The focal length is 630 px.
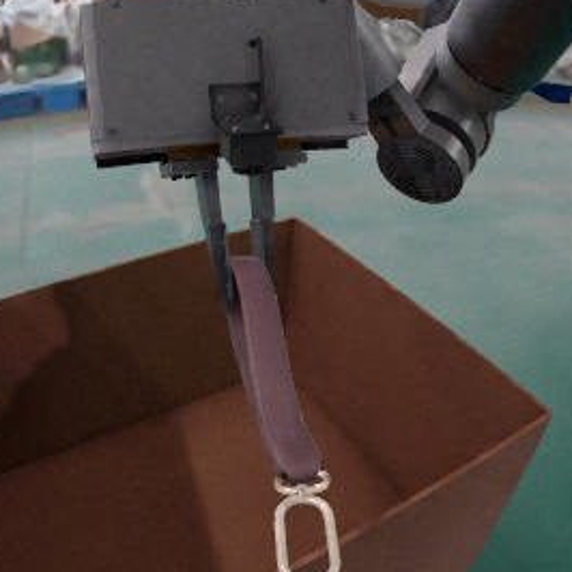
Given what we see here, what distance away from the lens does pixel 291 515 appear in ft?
2.309

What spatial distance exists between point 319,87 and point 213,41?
0.203 feet

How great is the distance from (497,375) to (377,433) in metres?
0.230

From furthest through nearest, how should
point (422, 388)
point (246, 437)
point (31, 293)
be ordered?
point (246, 437), point (422, 388), point (31, 293)

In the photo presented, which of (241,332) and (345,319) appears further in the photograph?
(345,319)

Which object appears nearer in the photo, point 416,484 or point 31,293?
point 31,293

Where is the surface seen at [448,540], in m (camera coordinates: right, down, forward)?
(0.156, 0.231, 0.543)

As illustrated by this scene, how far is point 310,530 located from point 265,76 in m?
0.532

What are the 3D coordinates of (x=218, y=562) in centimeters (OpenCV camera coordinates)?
(-7.0, 30.0, 64.0)

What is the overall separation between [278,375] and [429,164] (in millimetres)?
261

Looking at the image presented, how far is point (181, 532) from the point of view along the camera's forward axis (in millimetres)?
669

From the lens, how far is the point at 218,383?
33.90 inches

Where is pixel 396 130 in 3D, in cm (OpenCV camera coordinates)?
(8.6, -12.0, 47.6)

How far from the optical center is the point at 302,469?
256 millimetres

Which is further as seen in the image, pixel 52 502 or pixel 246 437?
pixel 246 437

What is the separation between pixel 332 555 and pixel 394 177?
1.176 ft

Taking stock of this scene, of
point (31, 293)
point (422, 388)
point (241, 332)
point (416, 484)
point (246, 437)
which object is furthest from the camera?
point (246, 437)

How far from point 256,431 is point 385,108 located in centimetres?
49.1

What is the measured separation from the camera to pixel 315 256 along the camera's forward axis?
2.551ft

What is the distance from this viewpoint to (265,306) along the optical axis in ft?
1.056

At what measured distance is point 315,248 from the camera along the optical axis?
2.534ft

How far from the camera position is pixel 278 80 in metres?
0.331

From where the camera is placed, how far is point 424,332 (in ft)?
2.119
